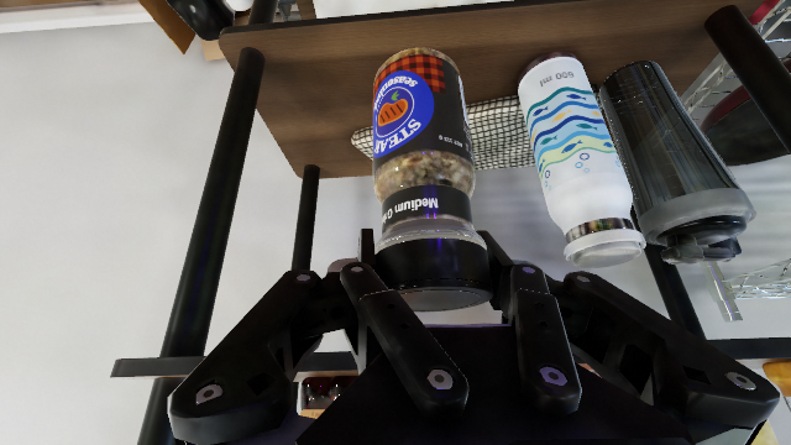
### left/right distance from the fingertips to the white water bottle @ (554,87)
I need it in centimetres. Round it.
Right: 18 centimetres

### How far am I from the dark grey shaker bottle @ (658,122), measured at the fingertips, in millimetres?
364 millimetres

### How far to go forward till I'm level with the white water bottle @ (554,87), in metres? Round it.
0.24 metres

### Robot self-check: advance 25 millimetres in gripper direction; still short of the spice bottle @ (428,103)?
No

